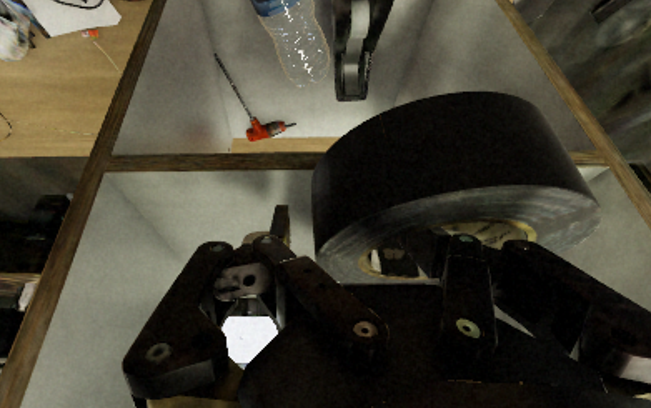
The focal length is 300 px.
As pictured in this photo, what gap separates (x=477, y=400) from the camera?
0.132 ft

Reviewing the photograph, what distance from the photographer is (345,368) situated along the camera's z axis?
0.070 meters

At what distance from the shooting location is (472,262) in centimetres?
10.5

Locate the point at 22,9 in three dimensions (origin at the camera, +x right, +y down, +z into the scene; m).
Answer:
(-0.649, -0.417, 0.576)

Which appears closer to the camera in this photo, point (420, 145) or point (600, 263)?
point (420, 145)

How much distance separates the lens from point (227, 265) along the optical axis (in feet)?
0.357

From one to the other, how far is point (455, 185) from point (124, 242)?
184 mm

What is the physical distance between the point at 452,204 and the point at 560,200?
1.53 inches

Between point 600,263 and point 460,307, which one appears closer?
point 460,307

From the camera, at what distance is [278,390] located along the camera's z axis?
6.4cm

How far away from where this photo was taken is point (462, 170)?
0.114 meters

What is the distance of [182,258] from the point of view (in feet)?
0.899

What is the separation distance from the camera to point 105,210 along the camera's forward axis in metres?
0.156

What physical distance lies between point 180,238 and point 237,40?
30.2cm

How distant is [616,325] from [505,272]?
1.45 inches

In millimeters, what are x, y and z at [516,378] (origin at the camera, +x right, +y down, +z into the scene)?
(42, 39, 72)

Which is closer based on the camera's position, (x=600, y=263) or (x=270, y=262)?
(x=270, y=262)
